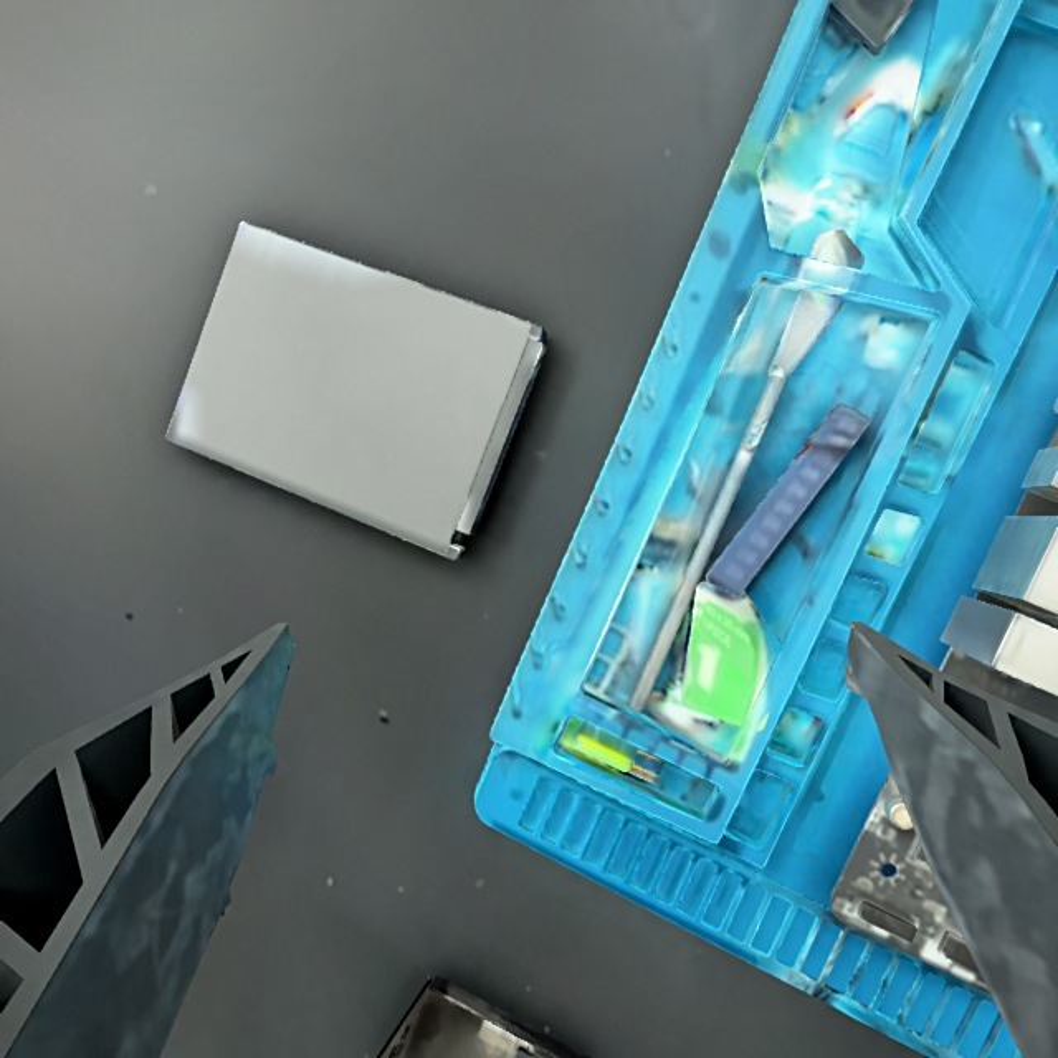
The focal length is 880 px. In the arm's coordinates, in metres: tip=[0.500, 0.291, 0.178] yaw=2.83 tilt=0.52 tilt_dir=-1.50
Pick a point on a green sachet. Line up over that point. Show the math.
Green sachet: pixel (729, 681)
Where the gripper would land: (637, 602)
Error right in the picture ≈ 0.025 m
Error up in the picture ≈ -0.020 m
Picture right, in the arm's axes = (cos(yaw), sin(yaw)) = (cos(2.83), sin(2.83)) = (-0.952, 0.307)
Picture up, in the arm's axes = (-sin(yaw), cos(yaw)) = (-0.307, -0.952)
Move = error right × picture right + error up × picture up = 0.025 × (-0.952, 0.307) + (-0.020) × (-0.307, -0.952) = (-0.018, 0.027) m
Goal = tip + move = (0.500, 0.291) + (-0.018, 0.027) = (0.482, 0.318) m
Length of the move = √((-0.018)² + 0.027²) = 0.032 m
Lined up to begin with (within 0.02 m)? 0.032 ≥ 0.02, so no
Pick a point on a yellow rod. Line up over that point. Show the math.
Yellow rod: pixel (587, 738)
Where the gripper would land: (637, 602)
Error right in the picture ≈ -0.013 m
Error up in the picture ≈ -0.037 m
Picture right, in the arm's axes = (cos(yaw), sin(yaw)) = (cos(2.83), sin(2.83)) = (-0.952, 0.307)
Picture up, in the arm's axes = (-sin(yaw), cos(yaw)) = (-0.307, -0.952)
Move = error right × picture right + error up × picture up = -0.013 × (-0.952, 0.307) + (-0.037) × (-0.307, -0.952) = (0.024, 0.031) m
Goal = tip + move = (0.500, 0.291) + (0.024, 0.031) = (0.524, 0.322) m
Length of the move = √(0.024² + 0.031²) = 0.039 m
Lined up to begin with (within 0.02 m)? 0.039 ≥ 0.02, so no
